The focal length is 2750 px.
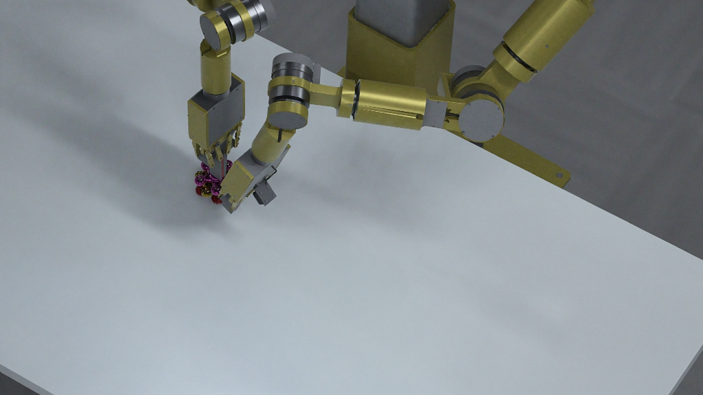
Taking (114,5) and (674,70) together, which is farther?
(674,70)

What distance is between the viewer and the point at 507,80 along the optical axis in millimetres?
4264

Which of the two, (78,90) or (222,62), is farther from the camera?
(78,90)

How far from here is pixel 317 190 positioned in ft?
14.964

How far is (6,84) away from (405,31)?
2.250 feet

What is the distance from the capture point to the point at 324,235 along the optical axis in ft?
14.778

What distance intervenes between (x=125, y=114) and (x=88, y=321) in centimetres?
43.0

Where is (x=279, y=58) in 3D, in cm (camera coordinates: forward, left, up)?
(419.7, 11.1, 21.2)

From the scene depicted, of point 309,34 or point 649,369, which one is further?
point 309,34

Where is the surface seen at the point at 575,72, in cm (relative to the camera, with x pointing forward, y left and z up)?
(569.2, -46.4, 26.0)

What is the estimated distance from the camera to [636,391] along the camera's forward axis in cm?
433.7

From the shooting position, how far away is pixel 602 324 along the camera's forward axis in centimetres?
441.3

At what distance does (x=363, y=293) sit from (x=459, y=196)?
25.7 centimetres

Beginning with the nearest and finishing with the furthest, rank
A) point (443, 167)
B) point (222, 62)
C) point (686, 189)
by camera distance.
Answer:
1. point (222, 62)
2. point (443, 167)
3. point (686, 189)

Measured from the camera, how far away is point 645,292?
445.5 cm

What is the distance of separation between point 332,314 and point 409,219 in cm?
23.2

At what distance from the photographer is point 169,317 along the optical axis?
439.5 cm

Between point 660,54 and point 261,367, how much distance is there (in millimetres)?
1693

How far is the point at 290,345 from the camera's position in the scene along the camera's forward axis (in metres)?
4.369

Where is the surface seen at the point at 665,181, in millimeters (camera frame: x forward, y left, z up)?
(5524, -632, 32)

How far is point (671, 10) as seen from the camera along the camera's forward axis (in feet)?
19.044

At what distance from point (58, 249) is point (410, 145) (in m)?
0.622

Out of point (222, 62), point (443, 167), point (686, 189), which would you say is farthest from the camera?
point (686, 189)
